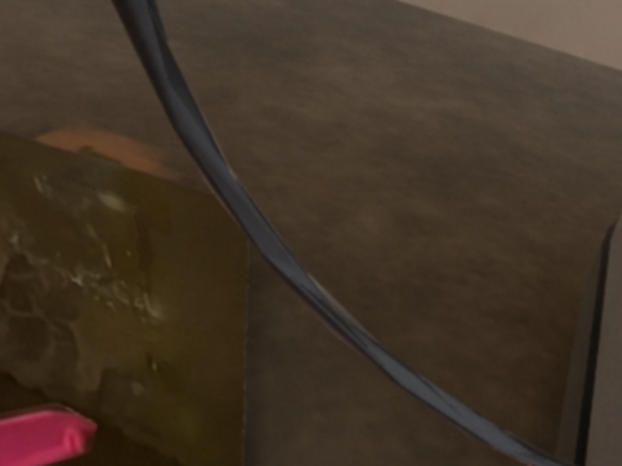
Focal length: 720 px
* **the surface at [494, 374] vs the surface at [433, 59] closest:** The surface at [494, 374]
* **the surface at [534, 9] distance from lens:** 1475 millimeters
* **camera range to the surface at [397, 378]:** 150 millimeters
* **the surface at [428, 311] distance to camera:** 602 millimeters
* **the surface at [87, 238] distance from lens:** 509 millimeters
* **lens-to-surface at [281, 45] distance:** 1147 millimeters
